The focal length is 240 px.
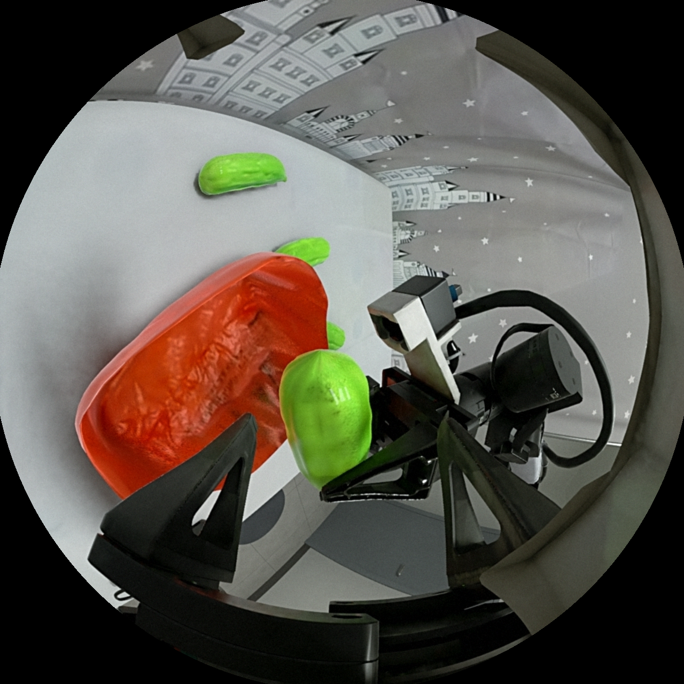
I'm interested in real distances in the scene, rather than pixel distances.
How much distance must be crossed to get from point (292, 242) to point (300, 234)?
52 millimetres

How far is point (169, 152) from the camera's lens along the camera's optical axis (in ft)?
0.50

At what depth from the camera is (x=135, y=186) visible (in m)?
0.14

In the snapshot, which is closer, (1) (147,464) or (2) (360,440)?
(2) (360,440)

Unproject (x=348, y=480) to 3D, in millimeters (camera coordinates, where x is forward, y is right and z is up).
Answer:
(121, 4, -78)

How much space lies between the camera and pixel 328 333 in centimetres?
37.5

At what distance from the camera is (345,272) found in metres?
0.47

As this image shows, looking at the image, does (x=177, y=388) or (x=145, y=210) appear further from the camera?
(x=177, y=388)

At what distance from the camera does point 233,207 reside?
24.2 centimetres

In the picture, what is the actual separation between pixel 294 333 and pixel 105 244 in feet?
0.83

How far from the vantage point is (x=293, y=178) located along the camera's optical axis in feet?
1.01

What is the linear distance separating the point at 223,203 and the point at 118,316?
0.17 m

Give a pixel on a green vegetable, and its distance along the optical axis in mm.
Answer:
(318, 385), 101 mm

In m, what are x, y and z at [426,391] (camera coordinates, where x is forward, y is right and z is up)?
(0.170, 0.063, -0.037)

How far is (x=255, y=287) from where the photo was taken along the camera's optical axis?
0.956 feet

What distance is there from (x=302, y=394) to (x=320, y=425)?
0.054 ft

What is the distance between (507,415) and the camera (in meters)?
0.20

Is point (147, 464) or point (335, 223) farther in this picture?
point (335, 223)
